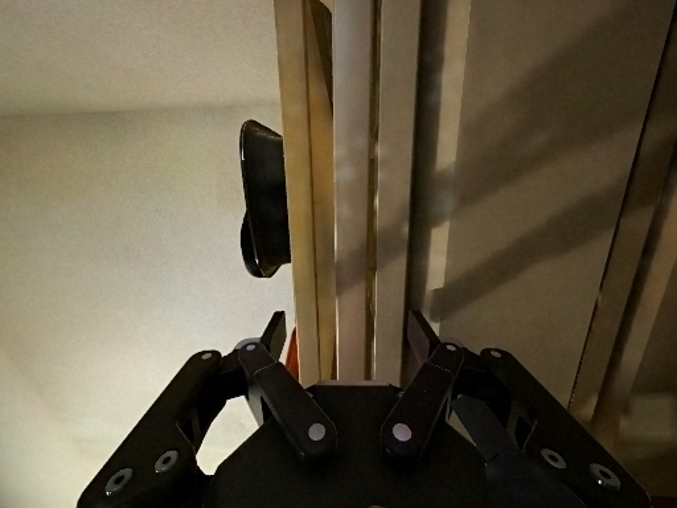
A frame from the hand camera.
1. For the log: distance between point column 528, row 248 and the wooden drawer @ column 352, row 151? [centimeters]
~12.5 cm.
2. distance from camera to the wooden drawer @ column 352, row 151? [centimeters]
~13.6 cm.
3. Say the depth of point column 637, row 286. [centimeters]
~15.3 cm.
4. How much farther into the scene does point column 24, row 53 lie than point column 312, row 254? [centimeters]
~20.5 cm.
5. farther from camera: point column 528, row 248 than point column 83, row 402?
No.
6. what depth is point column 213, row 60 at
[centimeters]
~40.8 cm.
